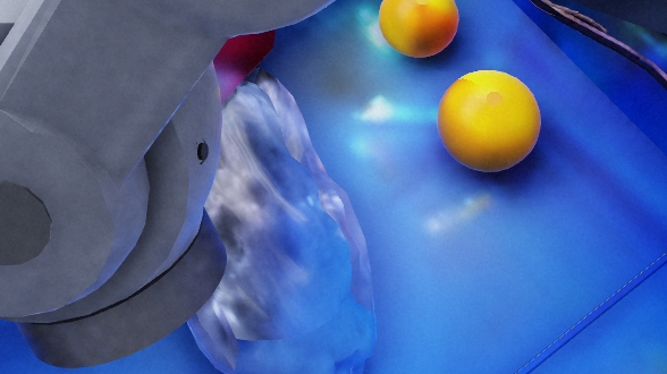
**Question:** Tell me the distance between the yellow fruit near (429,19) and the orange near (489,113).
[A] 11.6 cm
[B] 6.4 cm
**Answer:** B

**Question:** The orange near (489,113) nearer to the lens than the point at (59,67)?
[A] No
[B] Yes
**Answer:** A

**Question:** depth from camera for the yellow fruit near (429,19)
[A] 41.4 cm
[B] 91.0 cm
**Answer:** B

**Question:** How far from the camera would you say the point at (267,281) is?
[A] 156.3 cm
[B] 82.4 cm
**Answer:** B

